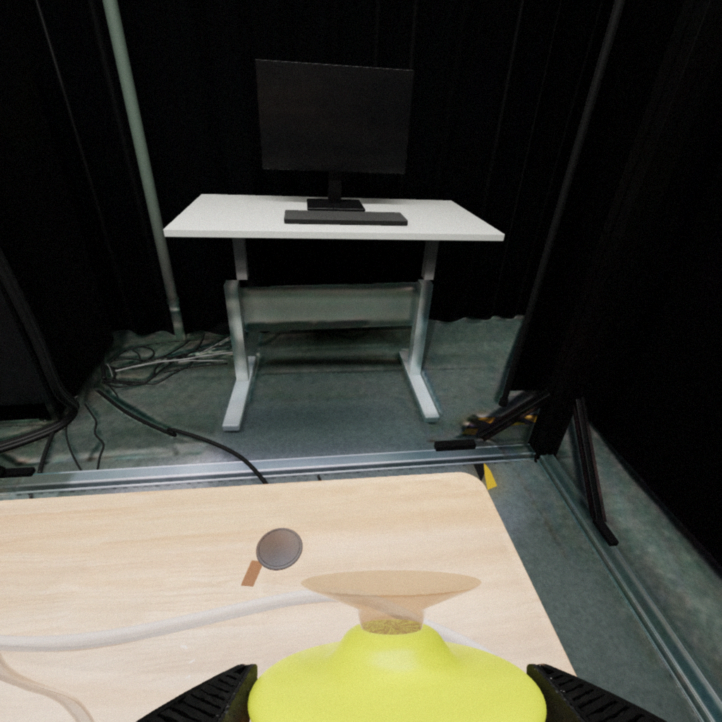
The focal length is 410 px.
viewer distance to the spot at (510, 544) = 44 cm
viewer distance to the spot at (35, 405) = 148 cm
viewer distance to the spot at (639, 558) = 119 cm
viewer distance to the spot at (616, 512) = 132 cm
viewer distance to the spot at (632, 428) = 143 cm
viewer distance to the spot at (102, 392) = 170 cm
the spot at (564, 477) depth = 140 cm
